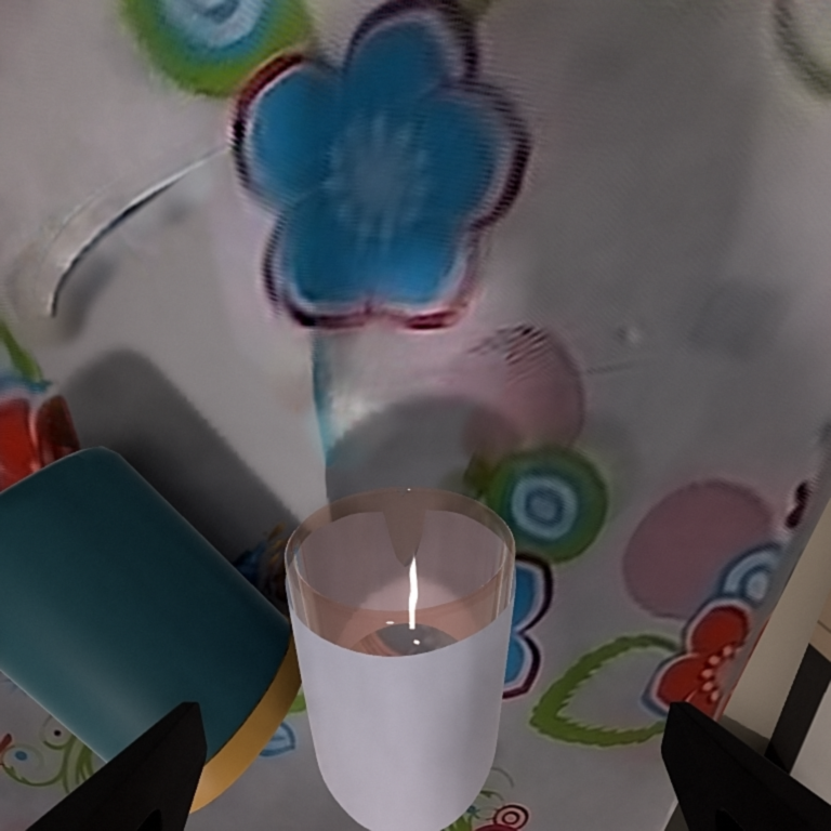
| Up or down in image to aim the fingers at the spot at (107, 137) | up |
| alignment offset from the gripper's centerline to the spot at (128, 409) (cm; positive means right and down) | (-10.9, -4.0) |
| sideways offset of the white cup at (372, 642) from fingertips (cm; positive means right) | -1.4 |
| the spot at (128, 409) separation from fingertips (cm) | 14.5 |
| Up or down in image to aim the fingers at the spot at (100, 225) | up |
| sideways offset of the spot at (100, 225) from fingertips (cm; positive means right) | -10.7 |
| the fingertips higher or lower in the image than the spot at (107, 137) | lower |
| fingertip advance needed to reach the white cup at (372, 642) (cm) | 1.9 |
